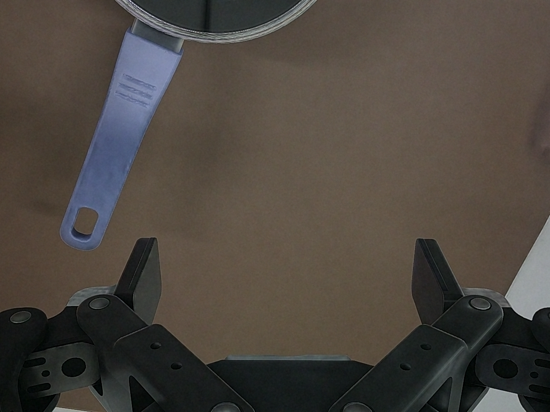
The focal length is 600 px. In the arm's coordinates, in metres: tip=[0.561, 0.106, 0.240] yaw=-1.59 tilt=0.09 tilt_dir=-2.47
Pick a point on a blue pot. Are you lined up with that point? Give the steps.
Blue pot: pixel (147, 77)
Going straight down, the gripper lands at: (257, 47)
Offset right in the picture ≈ -0.076 m
Offset up in the picture ≈ 0.000 m
Picture right, in the arm's axes = (cos(yaw), sin(yaw)) = (cos(-1.59), sin(-1.59)) = (-0.019, -1.000)
Picture up, in the arm's axes = (-sin(yaw), cos(yaw)) = (1.000, -0.019)
Move = offset right × picture right + offset up × picture up = -0.076 × (-0.019, -1.000) + 0.000 × (1.000, -0.019) = (0.001, 0.076) m
New position = tip + move = (0.561, 0.106) + (0.001, 0.076) = (0.562, 0.182) m
Length of the move = √(0.001² + 0.076²) = 0.076 m
Lined up (within 0.02 m)? 0.076 ≥ 0.02, so no
